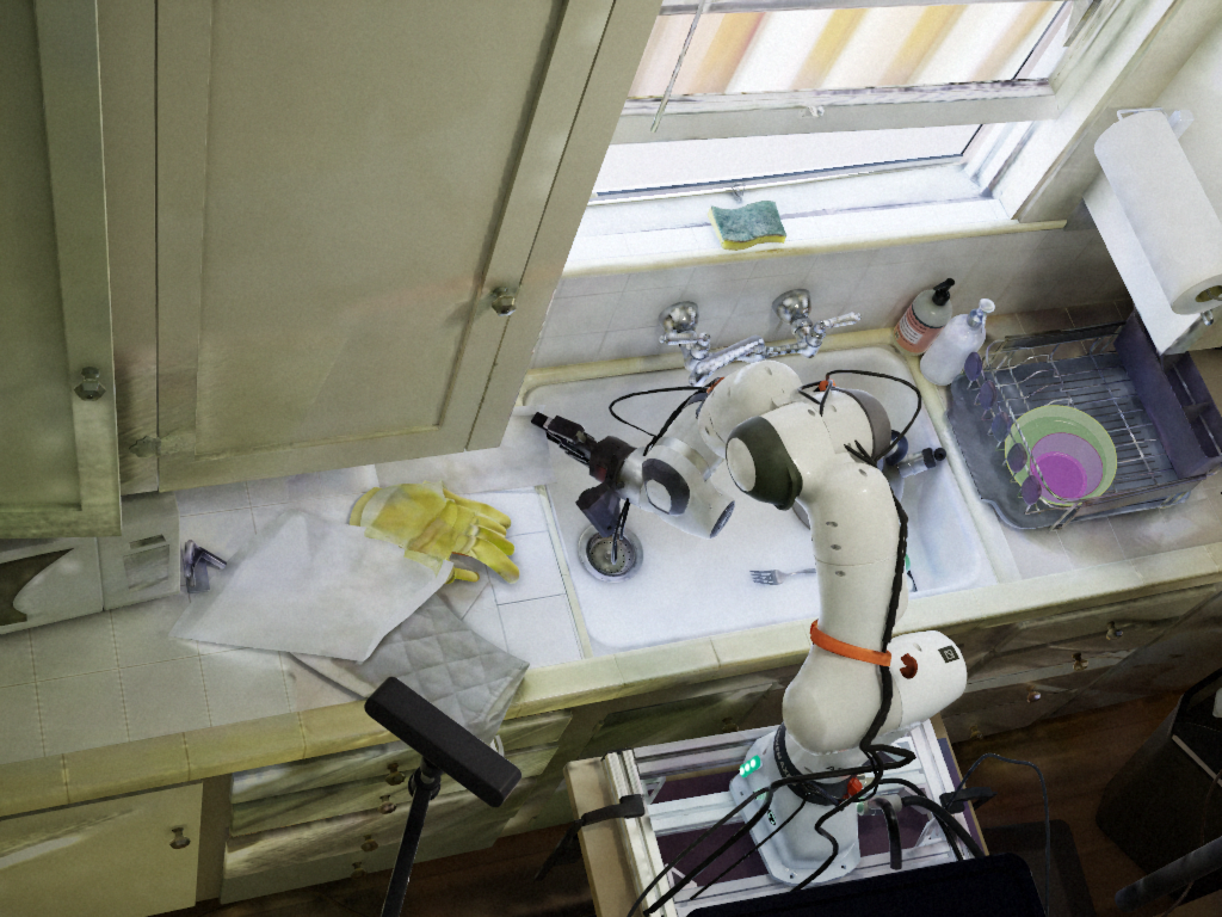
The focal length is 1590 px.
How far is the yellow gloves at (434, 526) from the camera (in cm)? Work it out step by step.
Physical size ≈ 26.1 cm
Edges: (368, 491), (520, 571)
Size in the image = √((520 − 368)² + (571 − 491)²) = 172 px
Depth = focal length × physical size / size in the image = 1590 × 26.1 / 172 = 241.3 cm
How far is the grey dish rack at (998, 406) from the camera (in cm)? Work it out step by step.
Physical size ≈ 34.2 cm
Edges: (1061, 329), (1100, 517)
Size in the image = √((1100 − 1061)² + (517 − 329)²) = 192 px
Depth = focal length × physical size / size in the image = 1590 × 34.2 / 192 = 283.2 cm
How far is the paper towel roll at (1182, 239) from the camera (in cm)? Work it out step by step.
Physical size ≈ 30.3 cm
Edges: (1123, 118), (1216, 306)
Size in the image = √((1216 − 1123)² + (306 − 118)²) = 210 px
Depth = focal length × physical size / size in the image = 1590 × 30.3 / 210 = 229.4 cm
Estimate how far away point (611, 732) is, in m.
2.61
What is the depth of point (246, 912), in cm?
297.6
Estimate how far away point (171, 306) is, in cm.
163.2
